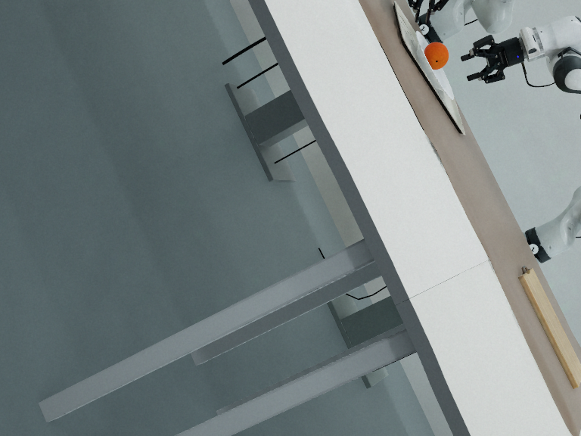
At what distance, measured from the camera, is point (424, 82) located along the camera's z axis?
259.5 centimetres

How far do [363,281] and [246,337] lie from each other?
0.329m

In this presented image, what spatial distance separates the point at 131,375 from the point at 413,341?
0.539m

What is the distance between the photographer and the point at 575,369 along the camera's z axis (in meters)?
2.487

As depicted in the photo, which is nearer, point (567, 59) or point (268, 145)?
point (567, 59)

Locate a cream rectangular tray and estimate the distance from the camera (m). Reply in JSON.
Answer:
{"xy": [450, 111], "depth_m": 2.754}

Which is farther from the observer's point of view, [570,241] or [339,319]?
[339,319]

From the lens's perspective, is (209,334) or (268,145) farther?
(268,145)

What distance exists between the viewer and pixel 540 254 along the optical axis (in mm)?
3040

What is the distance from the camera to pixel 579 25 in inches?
101.95

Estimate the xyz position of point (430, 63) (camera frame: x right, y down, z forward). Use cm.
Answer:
(40.3, -44.3, 267.8)

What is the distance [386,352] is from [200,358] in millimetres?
897

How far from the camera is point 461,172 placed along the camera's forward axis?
2430mm

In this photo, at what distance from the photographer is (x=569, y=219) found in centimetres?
302.2

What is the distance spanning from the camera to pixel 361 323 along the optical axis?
10.822ft

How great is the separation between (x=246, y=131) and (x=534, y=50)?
1194 millimetres

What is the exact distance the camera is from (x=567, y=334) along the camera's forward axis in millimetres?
2790

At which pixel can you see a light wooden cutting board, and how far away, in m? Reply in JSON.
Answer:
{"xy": [570, 360], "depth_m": 2.490}

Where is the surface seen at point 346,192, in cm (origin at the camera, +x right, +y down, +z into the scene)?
(8.9, -4.0, 148.2)
